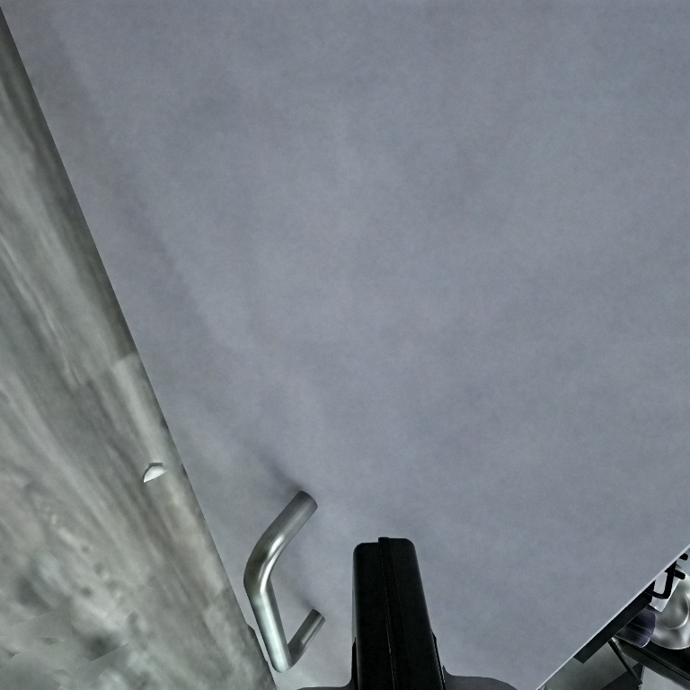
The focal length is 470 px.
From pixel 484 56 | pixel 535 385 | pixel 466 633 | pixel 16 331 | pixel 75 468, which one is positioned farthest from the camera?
pixel 75 468

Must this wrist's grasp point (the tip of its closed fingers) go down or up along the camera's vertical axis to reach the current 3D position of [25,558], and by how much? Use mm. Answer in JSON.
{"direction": "down", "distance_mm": 402}

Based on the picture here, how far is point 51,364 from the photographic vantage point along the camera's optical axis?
0.86 meters

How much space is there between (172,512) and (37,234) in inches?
35.06

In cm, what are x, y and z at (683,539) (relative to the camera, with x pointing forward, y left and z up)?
(7.3, -5.2, -3.0)

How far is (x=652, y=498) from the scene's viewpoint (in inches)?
2.82

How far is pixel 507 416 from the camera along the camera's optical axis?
0.08 m

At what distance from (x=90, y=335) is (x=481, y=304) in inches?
38.69

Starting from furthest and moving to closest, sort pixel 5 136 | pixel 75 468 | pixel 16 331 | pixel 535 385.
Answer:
pixel 75 468
pixel 16 331
pixel 5 136
pixel 535 385

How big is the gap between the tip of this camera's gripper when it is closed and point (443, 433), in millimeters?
32

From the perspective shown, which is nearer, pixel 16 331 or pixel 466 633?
pixel 466 633

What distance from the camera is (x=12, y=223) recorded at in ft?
2.36

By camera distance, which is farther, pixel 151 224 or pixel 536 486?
pixel 151 224

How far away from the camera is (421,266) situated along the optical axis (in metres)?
0.07

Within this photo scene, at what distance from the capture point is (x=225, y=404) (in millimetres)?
147

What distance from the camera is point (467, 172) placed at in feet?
0.20

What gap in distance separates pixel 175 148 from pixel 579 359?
0.08 m

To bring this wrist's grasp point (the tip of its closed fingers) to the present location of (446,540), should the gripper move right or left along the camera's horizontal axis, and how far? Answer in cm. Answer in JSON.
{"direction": "right", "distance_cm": 1.7}

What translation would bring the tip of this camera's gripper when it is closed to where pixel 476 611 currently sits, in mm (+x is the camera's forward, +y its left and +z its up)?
(35, -28, -24)

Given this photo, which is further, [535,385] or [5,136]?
[5,136]

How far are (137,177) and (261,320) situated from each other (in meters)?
0.04

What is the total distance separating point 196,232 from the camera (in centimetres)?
10.4

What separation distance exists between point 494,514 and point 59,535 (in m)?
1.21

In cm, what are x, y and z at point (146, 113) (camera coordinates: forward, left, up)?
(9.1, 3.9, 4.5)

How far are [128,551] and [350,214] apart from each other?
143.2cm

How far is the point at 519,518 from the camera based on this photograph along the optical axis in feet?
0.30

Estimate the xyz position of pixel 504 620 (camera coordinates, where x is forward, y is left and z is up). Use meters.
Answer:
(0.119, -0.041, -0.070)
